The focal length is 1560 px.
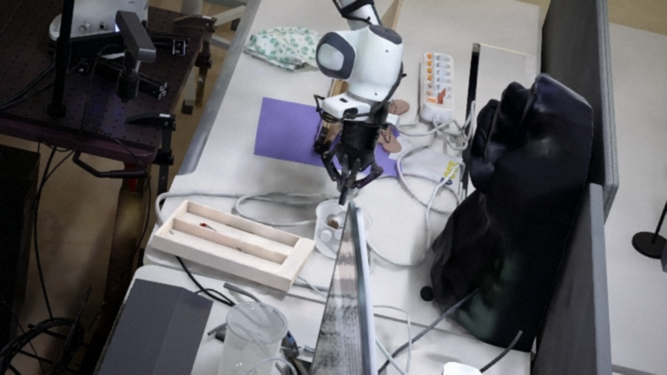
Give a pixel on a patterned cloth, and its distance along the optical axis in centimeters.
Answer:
(293,50), 373.5 centimeters

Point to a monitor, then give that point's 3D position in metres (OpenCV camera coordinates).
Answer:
[343, 312], at (0.015, 0.191, 2.371)

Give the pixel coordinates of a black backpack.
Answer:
(510, 271)

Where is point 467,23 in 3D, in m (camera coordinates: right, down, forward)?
(0.357, -0.436, 4.150)

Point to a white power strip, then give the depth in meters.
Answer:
(437, 86), 3.729 meters

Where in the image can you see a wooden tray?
(276, 259)

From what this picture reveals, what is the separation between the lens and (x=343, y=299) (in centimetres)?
238.8

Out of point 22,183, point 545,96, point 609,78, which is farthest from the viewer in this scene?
point 22,183

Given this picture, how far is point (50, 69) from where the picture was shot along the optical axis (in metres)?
3.342

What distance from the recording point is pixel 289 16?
398.4 cm

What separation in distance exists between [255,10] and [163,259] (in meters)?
1.146

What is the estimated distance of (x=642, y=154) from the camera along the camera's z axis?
372.3 cm

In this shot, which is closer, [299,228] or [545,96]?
[545,96]

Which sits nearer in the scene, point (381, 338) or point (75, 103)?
point (381, 338)

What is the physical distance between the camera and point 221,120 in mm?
3480

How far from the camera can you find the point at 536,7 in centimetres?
432.5

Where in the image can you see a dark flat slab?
[151,340]

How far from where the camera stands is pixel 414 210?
331.9cm

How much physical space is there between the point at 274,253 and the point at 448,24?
1299 millimetres

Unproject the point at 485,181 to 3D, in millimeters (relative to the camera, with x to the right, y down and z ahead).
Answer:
(278, -10, 2854)

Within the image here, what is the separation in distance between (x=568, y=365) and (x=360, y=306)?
20.09 inches

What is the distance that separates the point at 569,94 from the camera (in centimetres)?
289.0

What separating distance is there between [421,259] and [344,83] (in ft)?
2.108
